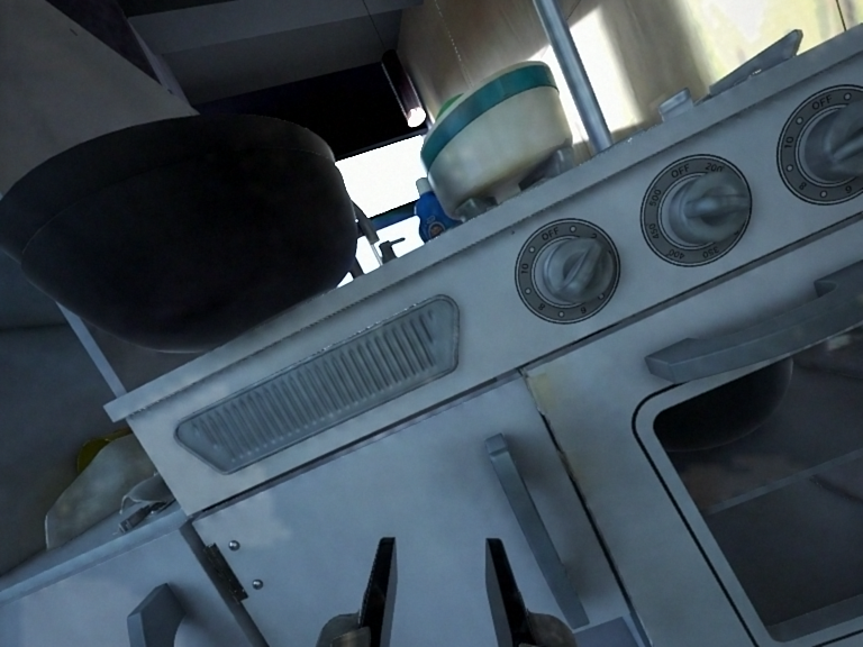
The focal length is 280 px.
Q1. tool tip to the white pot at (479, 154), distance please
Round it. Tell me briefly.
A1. Looks like 0.24 m.

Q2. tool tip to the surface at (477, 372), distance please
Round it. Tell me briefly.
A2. Looks like 0.09 m.

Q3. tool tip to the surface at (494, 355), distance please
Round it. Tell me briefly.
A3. Looks like 0.10 m.

